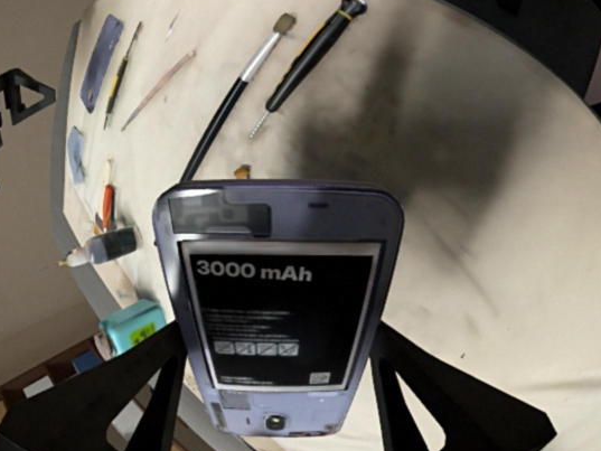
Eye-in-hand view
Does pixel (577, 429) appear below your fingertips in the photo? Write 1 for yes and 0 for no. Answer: 1
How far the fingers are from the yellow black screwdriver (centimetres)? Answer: 15.9cm
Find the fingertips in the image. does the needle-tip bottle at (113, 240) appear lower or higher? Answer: higher
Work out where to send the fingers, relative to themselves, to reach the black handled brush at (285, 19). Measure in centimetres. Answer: 0.4cm right / 15.4cm up / 12.5cm forward
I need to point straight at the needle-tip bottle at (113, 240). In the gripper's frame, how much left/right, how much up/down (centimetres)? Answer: 20.0cm left / 4.4cm down
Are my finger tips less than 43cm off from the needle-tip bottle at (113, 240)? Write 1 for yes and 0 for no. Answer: 1
